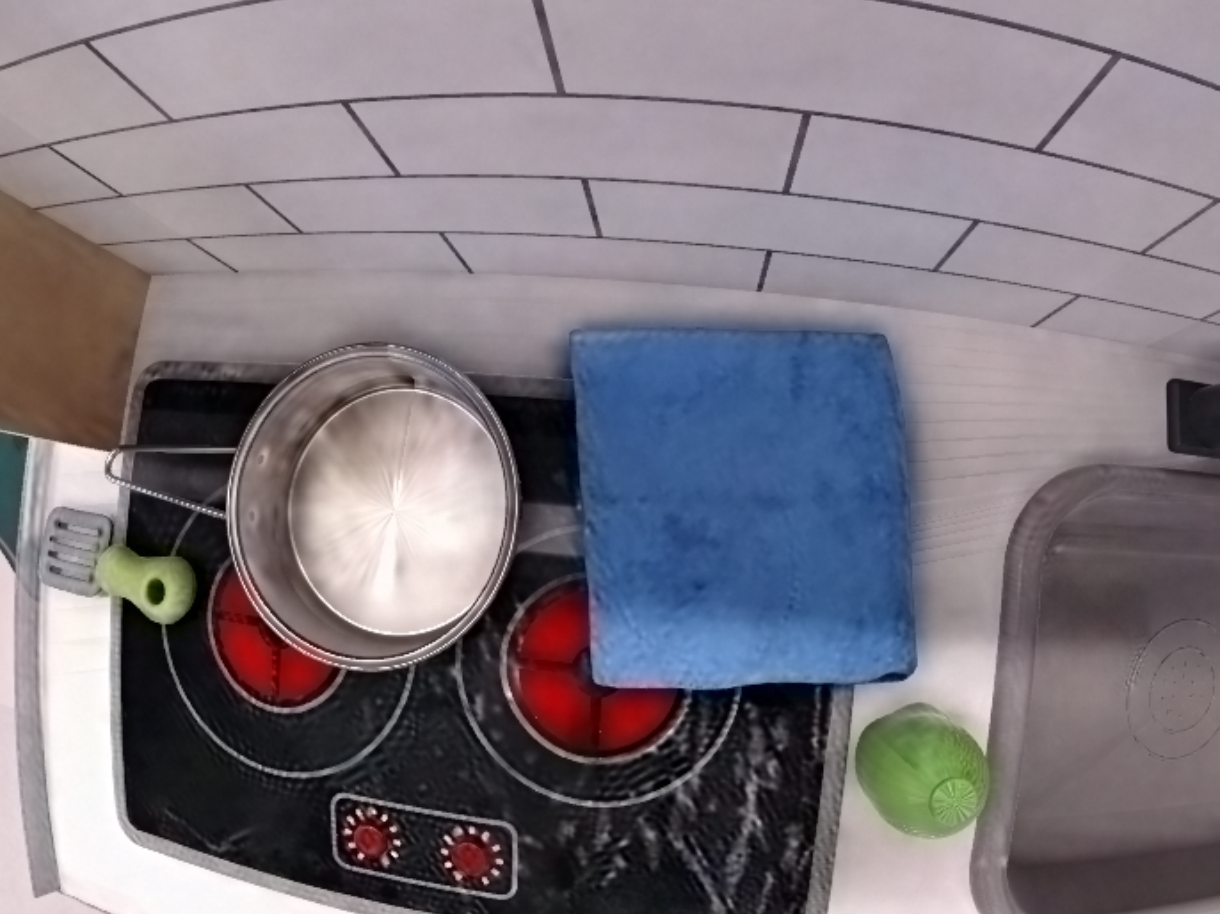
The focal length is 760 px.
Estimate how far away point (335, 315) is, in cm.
24.4
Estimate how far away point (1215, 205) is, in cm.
14.0
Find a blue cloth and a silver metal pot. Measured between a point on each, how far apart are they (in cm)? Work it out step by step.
Blue cloth: at (763, 436), depth ≈ 23.2 cm
Silver metal pot: at (360, 521), depth ≈ 23.3 cm
Offset in the image plane ≈ 13.4 cm
Depth offset = 23.3 − 23.2 = 0.1 cm
Distance = √(offset in the image plane² + depth offset²) = √(13.4² + 0.1²) = 13.4 cm
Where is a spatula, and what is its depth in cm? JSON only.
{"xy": [144, 584], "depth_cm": 21.8}
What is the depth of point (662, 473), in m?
0.231
